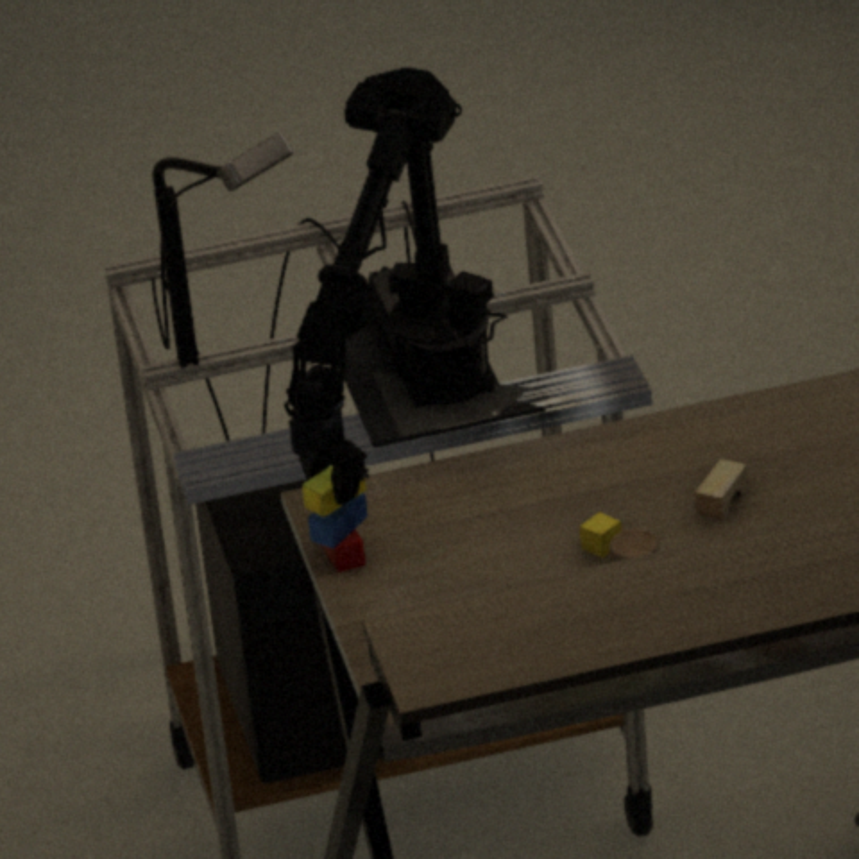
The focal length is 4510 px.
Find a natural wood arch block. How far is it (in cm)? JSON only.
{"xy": [713, 487], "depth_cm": 452.5}
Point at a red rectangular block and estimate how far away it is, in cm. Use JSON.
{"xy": [351, 559], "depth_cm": 451.4}
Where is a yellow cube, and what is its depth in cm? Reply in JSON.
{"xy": [593, 537], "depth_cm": 448.9}
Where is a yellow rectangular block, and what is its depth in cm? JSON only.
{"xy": [315, 501], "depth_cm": 447.6}
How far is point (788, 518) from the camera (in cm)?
452.0
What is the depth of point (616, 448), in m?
4.646
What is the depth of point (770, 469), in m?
4.589
